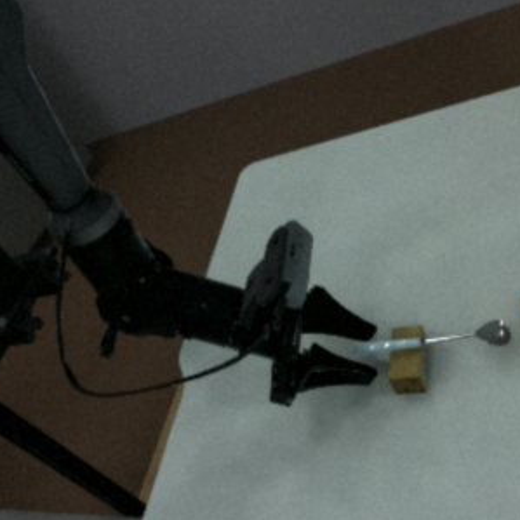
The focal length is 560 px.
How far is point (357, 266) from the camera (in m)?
0.67
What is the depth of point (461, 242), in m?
0.62
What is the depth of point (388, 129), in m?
0.82
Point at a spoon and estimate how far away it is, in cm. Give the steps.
Position in the image: (491, 336)
Edges: (363, 343), (511, 332)
Span in the image = √((511 - 363)² + (343 - 332)²) = 148 px
Real span ≈ 13.1 cm
Distance from the camera = focal length × real span / span in the image = 560 × 13.1 / 148 = 49.6 cm
